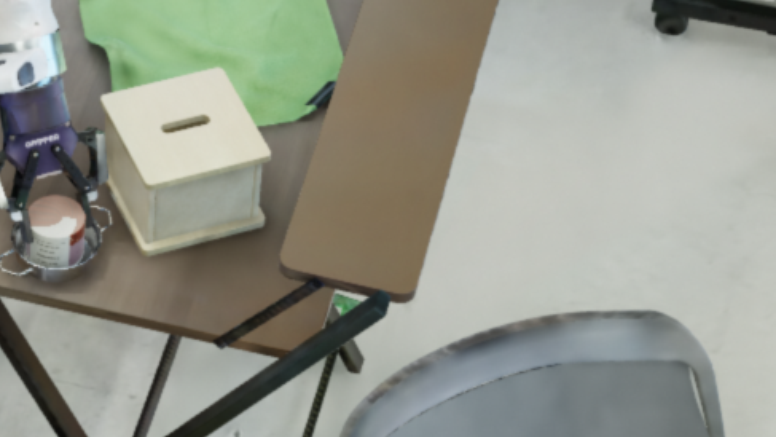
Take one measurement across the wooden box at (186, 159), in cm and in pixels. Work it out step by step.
Real size ≈ 18.6 cm
Edges: (166, 79), (206, 240)
Apparent size = √((206 − 166)² + (240 − 79)²) = 166 px
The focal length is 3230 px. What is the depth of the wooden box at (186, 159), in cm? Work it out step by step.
Depth = focal length × real size ÷ apparent size = 3230 × 18.6 ÷ 166 = 361.9 cm
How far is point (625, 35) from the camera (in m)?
4.84
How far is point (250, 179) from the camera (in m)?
3.55
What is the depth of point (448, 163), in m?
3.50
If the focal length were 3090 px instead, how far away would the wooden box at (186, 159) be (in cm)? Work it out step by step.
Depth = focal length × real size ÷ apparent size = 3090 × 18.6 ÷ 166 = 346.2 cm
